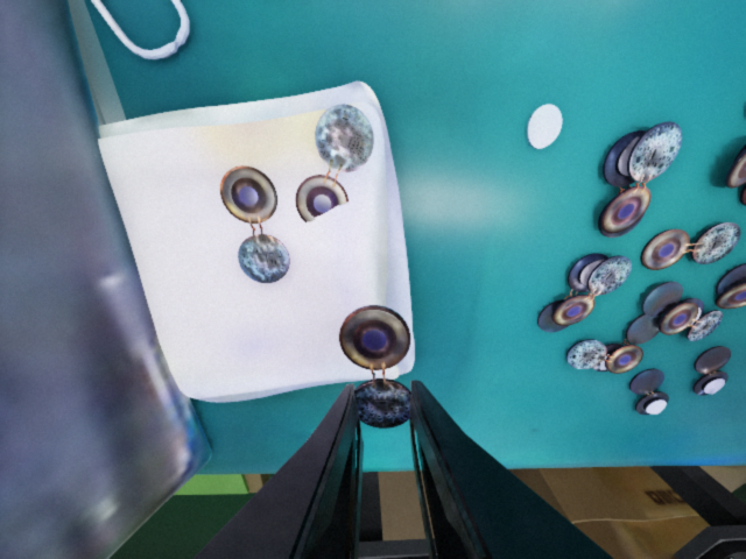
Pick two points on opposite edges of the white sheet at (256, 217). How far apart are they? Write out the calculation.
True size ≈ 15.5 cm
Edge pixels: (238, 103), (284, 392)
Apparent size = √((284 − 238)² + (392 − 103)²) = 293 px
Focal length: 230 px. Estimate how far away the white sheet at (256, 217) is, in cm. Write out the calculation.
Depth = focal length × true size / apparent size = 230 × 15.5 / 293 = 12.2 cm
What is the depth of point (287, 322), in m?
0.13
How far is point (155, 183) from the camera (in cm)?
10.1
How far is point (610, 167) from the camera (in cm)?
11.4
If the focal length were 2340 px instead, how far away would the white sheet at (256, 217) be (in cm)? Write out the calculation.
Depth = focal length × true size / apparent size = 2340 × 15.5 / 293 = 123.8 cm
